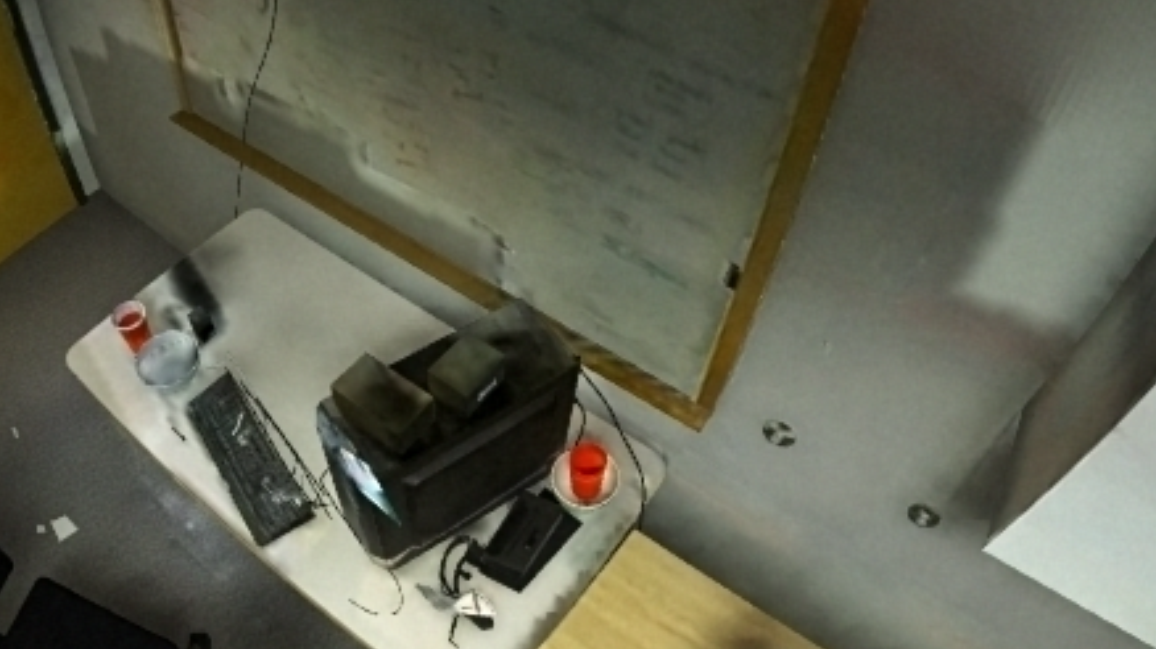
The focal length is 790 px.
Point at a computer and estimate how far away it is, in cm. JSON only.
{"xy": [497, 439], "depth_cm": 142.7}
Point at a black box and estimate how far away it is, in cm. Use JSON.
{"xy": [529, 531], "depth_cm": 160.9}
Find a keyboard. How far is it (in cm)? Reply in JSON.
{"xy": [215, 407], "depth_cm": 180.0}
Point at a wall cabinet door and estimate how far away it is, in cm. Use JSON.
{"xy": [1146, 534], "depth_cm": 76.4}
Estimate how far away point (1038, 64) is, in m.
0.832
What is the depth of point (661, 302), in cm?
154.6
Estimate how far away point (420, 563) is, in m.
1.606
